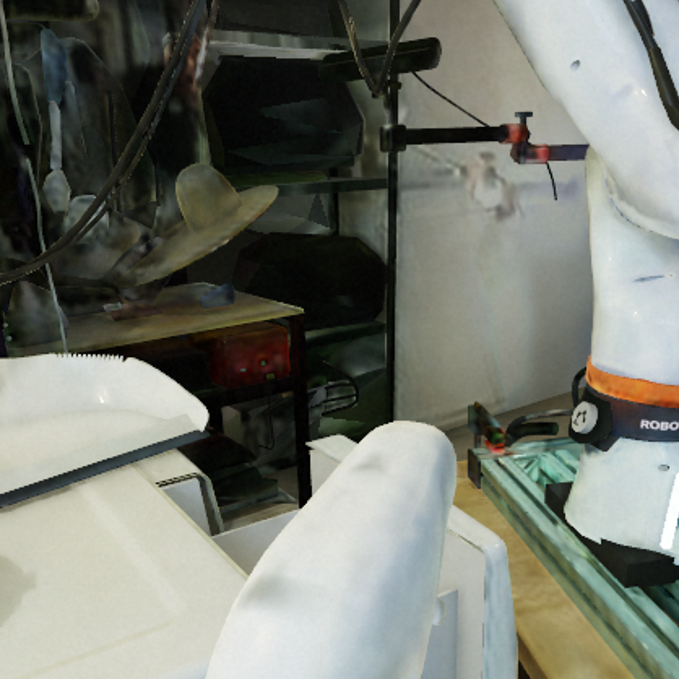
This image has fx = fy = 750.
[request] How far does the camera sit from the surface at (x=598, y=33)?
[reply] about 56.9 centimetres
[request] I need to know: is the surface at (x=90, y=273) nearer the camera than the surface at (x=161, y=177) is? Reply YES or NO.
[reply] YES
[request] Tell me the distance from the viewpoint to the surface at (x=211, y=567).
[reply] about 44.0 centimetres
